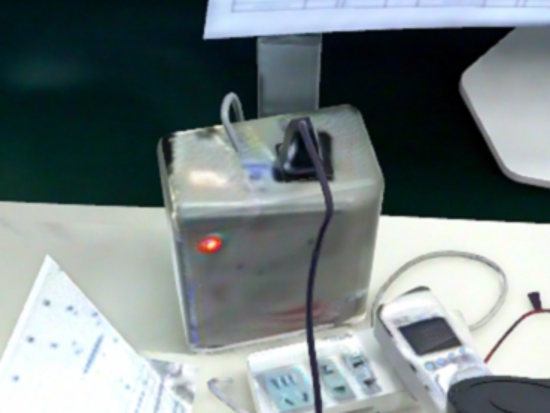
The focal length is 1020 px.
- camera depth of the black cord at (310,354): 75.6 cm
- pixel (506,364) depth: 93.3 cm
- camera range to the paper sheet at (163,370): 92.7 cm
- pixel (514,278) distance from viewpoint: 98.8 cm
